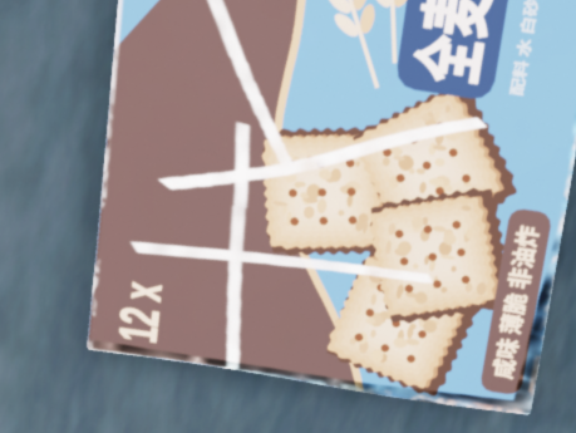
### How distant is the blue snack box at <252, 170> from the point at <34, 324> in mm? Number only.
120

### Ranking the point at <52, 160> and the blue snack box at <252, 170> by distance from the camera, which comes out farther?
point at <52, 160>

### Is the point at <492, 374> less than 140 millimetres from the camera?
no

